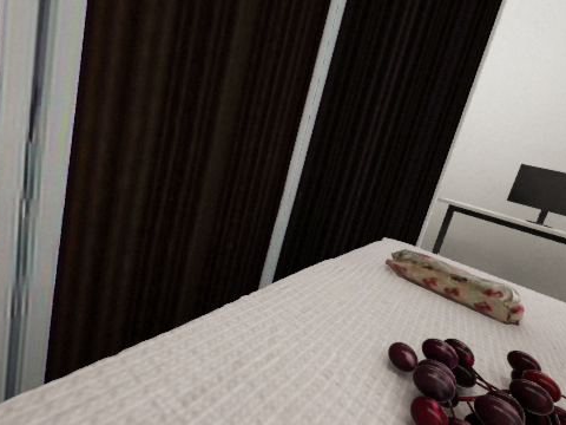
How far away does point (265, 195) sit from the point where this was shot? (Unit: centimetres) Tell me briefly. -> Roughly 64 cm.
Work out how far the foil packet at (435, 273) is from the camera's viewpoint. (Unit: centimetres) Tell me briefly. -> Maybe 38 cm.
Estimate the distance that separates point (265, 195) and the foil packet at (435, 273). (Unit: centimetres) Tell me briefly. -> Somewhere around 37 cm.
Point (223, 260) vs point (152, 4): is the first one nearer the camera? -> No.
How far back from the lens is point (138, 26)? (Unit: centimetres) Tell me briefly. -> Roughly 31 cm from the viewpoint.
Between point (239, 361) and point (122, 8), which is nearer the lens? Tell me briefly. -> Point (239, 361), it seems.
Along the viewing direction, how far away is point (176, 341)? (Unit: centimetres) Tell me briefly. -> The camera is 19 cm from point (176, 341).
